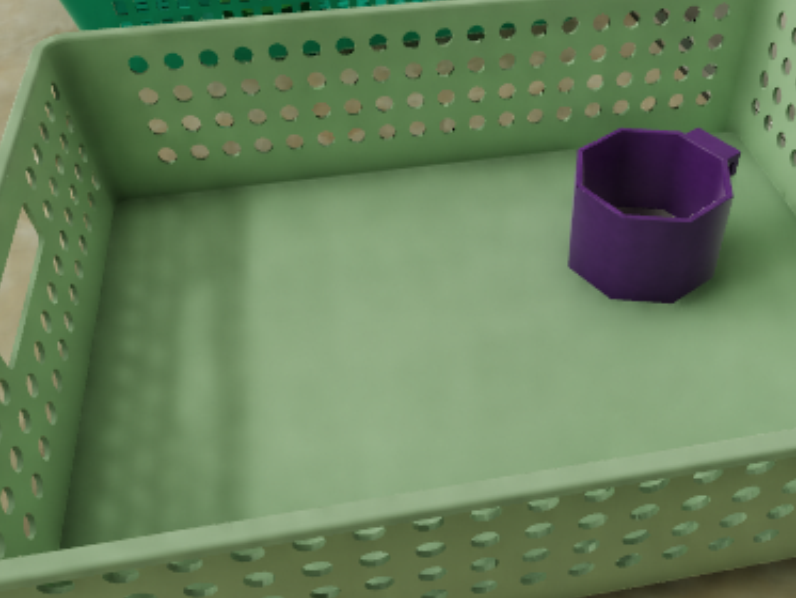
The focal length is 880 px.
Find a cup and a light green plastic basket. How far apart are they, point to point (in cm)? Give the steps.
Cup: pixel (675, 184), depth ~ 39.4 cm
Light green plastic basket: pixel (538, 441), depth ~ 31.8 cm
Offset across the image ~ 12.1 cm
Depth offset = 39.4 - 31.8 = 7.6 cm
Distance = sqrt(offset across the image**2 + depth offset**2) = sqrt(12.1**2 + 7.6**2) = 14.3 cm
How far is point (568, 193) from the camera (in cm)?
42.2
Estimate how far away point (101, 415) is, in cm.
32.5
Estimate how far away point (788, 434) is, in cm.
22.2
